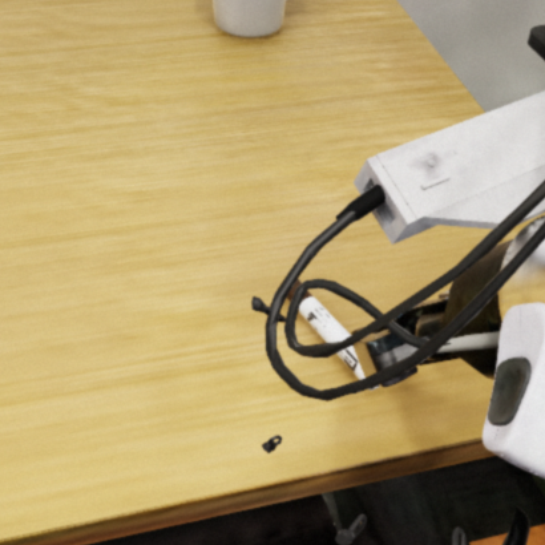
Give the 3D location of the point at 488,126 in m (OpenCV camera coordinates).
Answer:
(0.104, -0.069, 0.405)

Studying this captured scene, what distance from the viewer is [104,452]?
55.7 cm

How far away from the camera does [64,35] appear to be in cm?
97.5

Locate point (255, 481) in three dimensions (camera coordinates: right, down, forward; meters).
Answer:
(-0.011, 0.138, 0.543)

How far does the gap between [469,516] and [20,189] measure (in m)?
0.997

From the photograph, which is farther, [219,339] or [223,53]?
[223,53]

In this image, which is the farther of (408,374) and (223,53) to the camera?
(223,53)

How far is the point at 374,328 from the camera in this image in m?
0.294

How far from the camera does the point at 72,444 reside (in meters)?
0.561

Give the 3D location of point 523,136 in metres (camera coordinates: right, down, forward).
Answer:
(0.121, -0.065, 0.408)

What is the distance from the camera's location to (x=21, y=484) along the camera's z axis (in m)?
0.537

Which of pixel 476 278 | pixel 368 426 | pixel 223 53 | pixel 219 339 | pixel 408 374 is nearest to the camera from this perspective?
pixel 476 278

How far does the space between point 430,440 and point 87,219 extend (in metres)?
0.355

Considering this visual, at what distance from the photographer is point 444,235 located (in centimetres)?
73.5

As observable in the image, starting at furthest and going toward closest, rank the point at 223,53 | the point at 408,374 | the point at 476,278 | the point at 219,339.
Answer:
the point at 223,53 > the point at 219,339 > the point at 408,374 > the point at 476,278

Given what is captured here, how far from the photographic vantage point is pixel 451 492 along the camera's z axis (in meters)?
1.453

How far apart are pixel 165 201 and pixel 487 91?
965mm

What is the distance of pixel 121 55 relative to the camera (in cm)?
94.7

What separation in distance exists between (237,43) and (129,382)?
0.507 metres

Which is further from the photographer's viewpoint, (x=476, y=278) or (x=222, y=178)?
(x=222, y=178)

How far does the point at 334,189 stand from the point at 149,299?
215mm

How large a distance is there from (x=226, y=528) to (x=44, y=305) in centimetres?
35.9

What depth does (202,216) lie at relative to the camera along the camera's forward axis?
74.5 cm
